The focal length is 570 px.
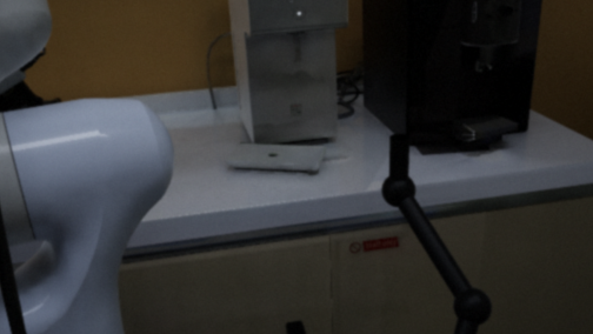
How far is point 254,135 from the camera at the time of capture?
116.6cm

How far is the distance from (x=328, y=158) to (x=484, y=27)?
1.262 feet

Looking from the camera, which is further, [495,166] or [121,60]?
[121,60]

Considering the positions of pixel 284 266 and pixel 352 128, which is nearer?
pixel 284 266

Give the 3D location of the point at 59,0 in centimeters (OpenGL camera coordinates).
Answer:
(-56.6, 39.8, -135.1)

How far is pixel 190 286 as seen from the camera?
1011 mm

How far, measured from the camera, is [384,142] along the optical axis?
120.0 centimetres

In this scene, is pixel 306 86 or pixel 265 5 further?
pixel 306 86

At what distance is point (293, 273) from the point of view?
104.3 centimetres

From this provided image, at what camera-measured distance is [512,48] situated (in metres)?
1.128

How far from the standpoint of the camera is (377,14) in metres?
1.239

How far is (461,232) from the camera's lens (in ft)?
3.546

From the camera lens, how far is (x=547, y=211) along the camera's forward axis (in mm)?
1101

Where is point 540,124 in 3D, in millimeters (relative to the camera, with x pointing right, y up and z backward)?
(542, 95, -1257)

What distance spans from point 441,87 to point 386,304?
443 millimetres

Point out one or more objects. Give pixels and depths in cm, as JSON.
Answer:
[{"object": "drip tray", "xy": [259, 153], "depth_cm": 111.4}]

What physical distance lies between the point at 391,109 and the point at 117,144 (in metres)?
0.857

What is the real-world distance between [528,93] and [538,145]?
0.113 m
